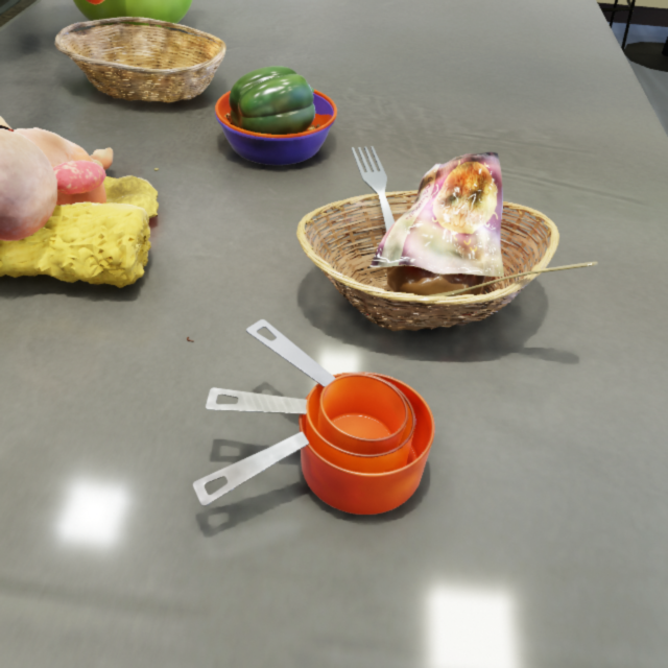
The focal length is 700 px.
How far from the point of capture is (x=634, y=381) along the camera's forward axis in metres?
0.569

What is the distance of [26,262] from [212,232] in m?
0.178

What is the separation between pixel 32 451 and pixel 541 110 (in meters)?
0.775

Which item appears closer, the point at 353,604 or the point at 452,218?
the point at 353,604

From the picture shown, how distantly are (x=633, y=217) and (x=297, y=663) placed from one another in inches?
23.17

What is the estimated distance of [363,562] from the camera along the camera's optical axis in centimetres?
43.8

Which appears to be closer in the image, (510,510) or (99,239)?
(510,510)

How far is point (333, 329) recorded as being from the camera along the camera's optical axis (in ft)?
1.962

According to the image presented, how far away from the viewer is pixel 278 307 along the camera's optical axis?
24.24 inches

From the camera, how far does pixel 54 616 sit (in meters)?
0.403

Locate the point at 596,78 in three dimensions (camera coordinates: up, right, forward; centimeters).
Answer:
(37.9, 38.9, 104.1)

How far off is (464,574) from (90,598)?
0.226 m

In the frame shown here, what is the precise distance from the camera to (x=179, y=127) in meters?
0.858

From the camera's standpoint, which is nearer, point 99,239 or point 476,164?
point 99,239

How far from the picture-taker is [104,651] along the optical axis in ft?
1.277

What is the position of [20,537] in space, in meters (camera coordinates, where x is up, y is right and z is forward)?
(-0.127, -0.196, 0.439)

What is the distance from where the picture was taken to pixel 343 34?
1124mm
